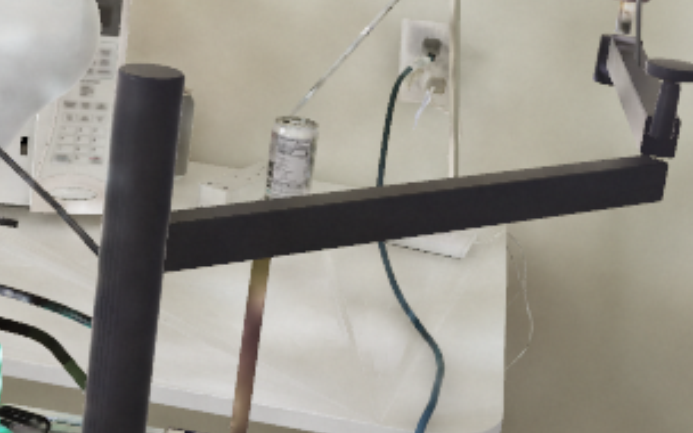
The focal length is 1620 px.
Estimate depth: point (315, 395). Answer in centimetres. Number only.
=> 158
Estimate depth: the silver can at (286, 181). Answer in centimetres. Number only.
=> 196
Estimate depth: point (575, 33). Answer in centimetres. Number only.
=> 224
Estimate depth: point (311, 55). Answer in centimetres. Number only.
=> 227
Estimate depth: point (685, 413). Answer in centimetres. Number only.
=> 238
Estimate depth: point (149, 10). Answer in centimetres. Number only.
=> 227
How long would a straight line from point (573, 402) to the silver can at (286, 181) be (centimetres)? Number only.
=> 67
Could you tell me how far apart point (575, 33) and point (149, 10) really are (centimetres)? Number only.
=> 59
